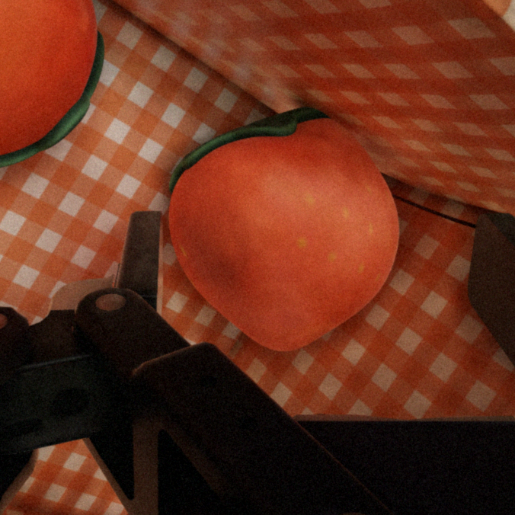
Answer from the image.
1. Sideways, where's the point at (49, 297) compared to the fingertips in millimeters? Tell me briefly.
Best guess: 62 mm to the left.
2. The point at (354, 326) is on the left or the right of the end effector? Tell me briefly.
right
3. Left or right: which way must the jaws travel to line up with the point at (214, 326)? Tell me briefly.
Going by the photo, left.
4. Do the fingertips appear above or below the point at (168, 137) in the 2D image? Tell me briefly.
The fingertips appear below the point at (168, 137) in the 2D image.
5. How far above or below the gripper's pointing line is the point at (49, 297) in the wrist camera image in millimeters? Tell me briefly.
The point at (49, 297) is 21 mm down.
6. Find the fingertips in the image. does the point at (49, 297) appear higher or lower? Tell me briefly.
In the image, the point at (49, 297) appears lower than the fingertips.
